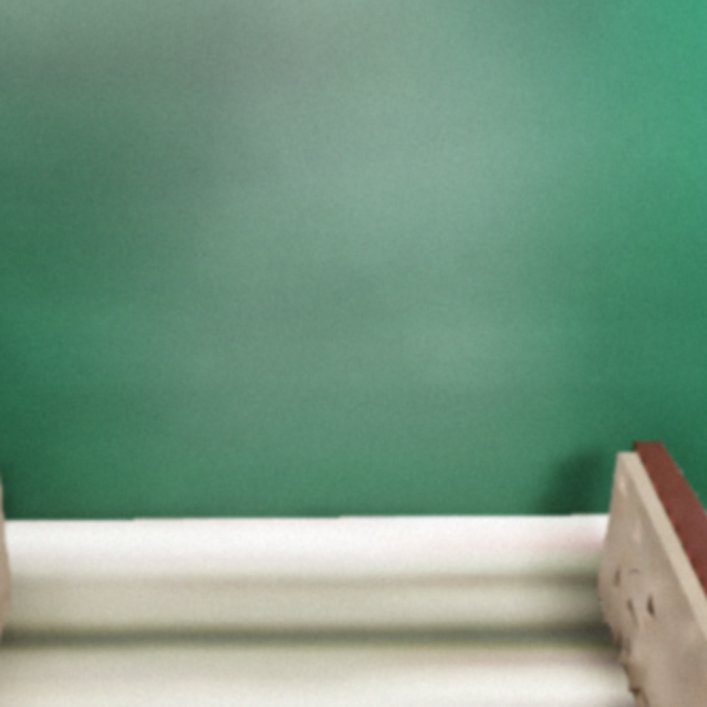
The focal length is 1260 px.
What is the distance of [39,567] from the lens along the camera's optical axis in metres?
0.169

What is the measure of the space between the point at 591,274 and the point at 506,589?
0.043m

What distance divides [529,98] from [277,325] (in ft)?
0.139

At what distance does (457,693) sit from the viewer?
0.149m

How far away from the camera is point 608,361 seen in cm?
16.7

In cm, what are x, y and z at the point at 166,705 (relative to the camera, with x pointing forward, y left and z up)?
(14.6, 2.2, -4.1)

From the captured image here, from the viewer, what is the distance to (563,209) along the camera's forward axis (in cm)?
15.6

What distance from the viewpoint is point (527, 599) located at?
0.546 ft

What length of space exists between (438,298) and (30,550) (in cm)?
6.5

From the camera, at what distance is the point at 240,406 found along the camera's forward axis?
0.549ft

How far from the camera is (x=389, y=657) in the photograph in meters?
0.152

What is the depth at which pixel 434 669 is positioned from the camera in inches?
5.96

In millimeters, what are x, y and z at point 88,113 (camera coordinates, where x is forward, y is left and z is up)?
(148, 31, 28)

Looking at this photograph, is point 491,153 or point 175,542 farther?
point 175,542

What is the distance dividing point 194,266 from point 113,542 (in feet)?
0.138

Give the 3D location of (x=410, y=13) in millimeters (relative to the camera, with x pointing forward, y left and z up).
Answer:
(144, -6, 39)

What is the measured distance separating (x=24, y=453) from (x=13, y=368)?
13mm

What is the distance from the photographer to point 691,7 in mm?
145

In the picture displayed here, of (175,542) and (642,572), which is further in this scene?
(175,542)

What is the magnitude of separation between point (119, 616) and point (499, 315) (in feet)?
0.205
